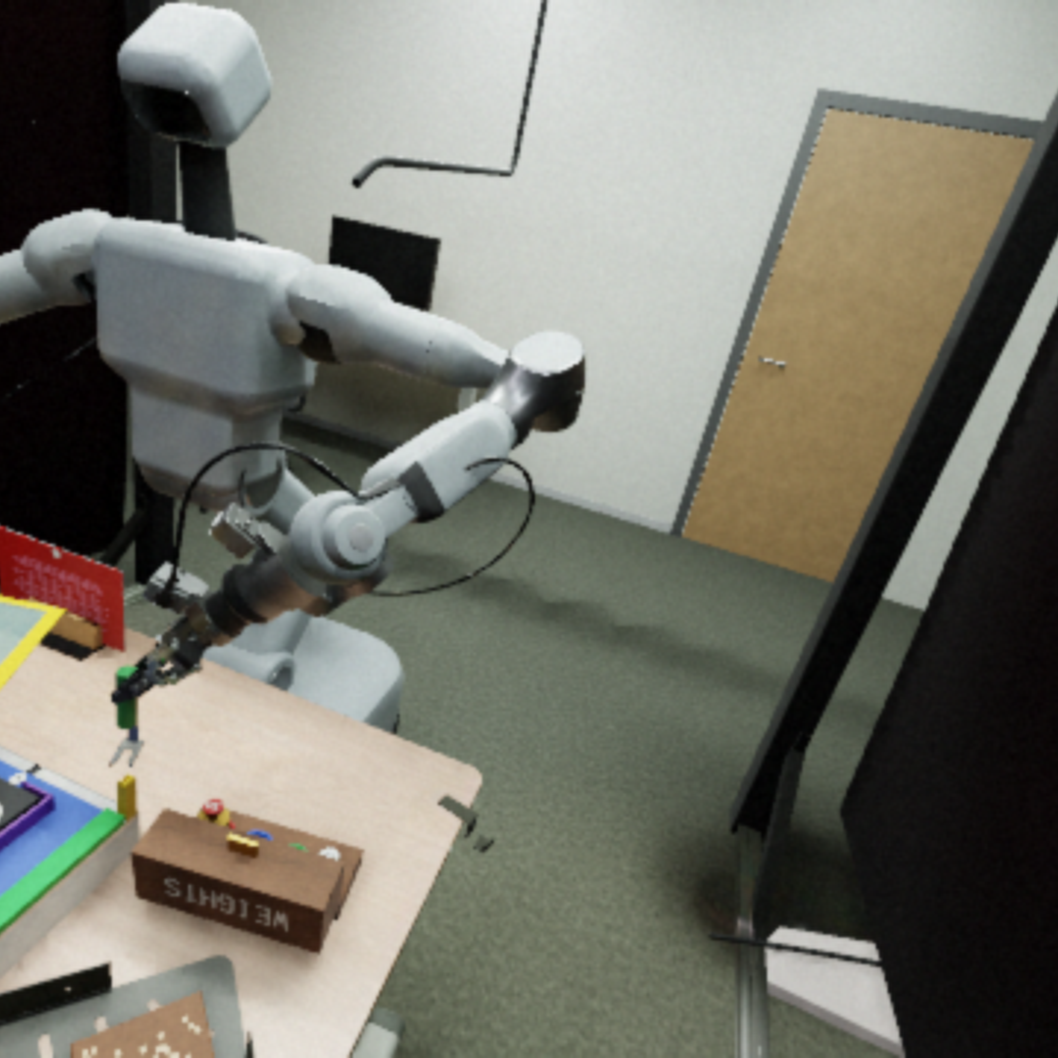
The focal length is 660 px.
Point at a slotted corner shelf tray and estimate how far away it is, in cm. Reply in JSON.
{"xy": [1, 1030], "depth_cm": 56.2}
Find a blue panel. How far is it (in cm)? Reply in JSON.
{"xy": [13, 868], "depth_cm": 63.0}
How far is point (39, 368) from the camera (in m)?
1.738
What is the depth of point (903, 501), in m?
1.337
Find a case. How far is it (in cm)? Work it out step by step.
Pixel: (207, 877)
Endpoints: (138, 840), (343, 902)
Size in the image = sqrt((343 - 138)**2 + (902 - 840)**2) = 214 px
Real size ~ 20.9 cm
Distance from the camera = focal length * real size / size in the image = 660 * 20.9 / 214 = 64.5 cm
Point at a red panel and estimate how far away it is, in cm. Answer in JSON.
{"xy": [48, 565], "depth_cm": 99.9}
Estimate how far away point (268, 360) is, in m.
0.967
